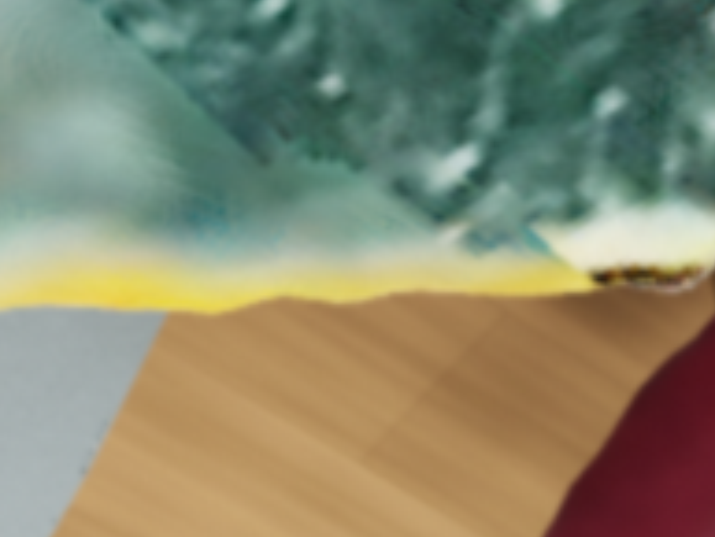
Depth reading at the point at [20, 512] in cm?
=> 78
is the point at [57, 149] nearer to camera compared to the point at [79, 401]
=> Yes
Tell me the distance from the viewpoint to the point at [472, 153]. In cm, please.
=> 11
